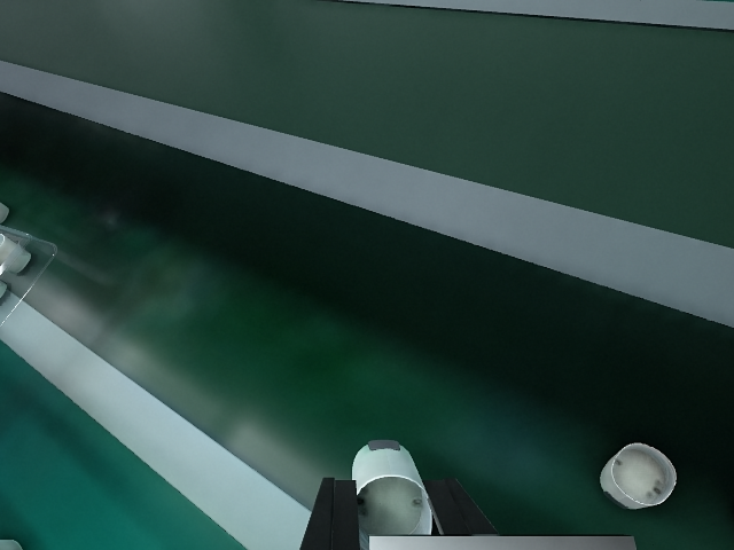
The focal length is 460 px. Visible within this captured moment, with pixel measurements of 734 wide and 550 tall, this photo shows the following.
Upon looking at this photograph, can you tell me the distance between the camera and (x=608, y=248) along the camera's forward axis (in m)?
0.351

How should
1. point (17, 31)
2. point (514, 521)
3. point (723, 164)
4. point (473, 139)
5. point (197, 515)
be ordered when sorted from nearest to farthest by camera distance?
point (514, 521) < point (197, 515) < point (723, 164) < point (473, 139) < point (17, 31)

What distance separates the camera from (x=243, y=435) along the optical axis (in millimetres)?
341

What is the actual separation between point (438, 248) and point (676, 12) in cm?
34.1

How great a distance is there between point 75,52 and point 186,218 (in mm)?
500

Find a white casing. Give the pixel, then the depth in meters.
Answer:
(631, 477), 0.257 meters

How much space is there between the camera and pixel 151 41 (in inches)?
27.13

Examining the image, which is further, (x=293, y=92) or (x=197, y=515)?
(x=293, y=92)

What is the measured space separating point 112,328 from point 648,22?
594mm

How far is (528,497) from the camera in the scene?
28.3 cm

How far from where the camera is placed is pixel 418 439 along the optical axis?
12.33 inches

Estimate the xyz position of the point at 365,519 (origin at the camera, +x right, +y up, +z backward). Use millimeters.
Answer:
(-1, -89, -167)

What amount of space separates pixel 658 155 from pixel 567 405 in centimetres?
22.7

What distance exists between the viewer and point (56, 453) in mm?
368

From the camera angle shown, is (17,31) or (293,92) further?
(17,31)

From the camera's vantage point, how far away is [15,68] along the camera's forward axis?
0.752 m

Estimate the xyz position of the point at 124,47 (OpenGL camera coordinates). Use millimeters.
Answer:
(-382, 357, -701)

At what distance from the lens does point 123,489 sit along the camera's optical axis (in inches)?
13.40
